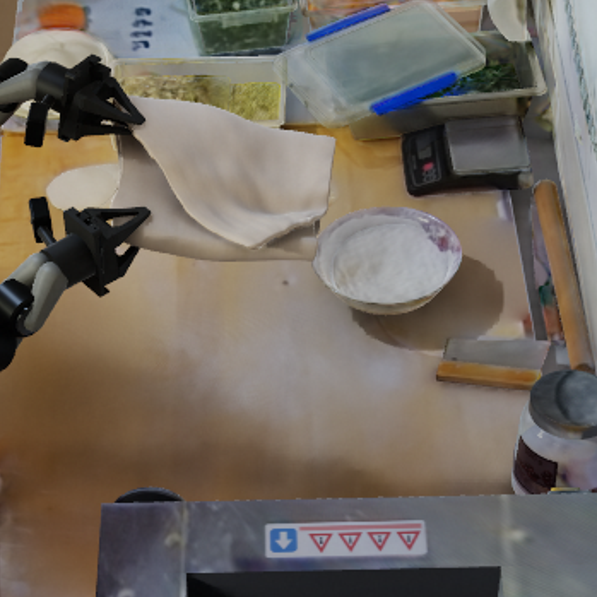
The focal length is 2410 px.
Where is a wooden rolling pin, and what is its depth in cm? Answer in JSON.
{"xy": [568, 313], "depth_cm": 357.8}
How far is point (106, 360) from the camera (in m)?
3.531
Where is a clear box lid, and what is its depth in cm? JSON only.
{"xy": [397, 67], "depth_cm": 386.5}
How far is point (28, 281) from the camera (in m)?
2.887
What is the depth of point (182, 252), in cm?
293.2
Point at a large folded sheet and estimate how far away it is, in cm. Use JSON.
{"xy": [206, 183], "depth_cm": 298.5}
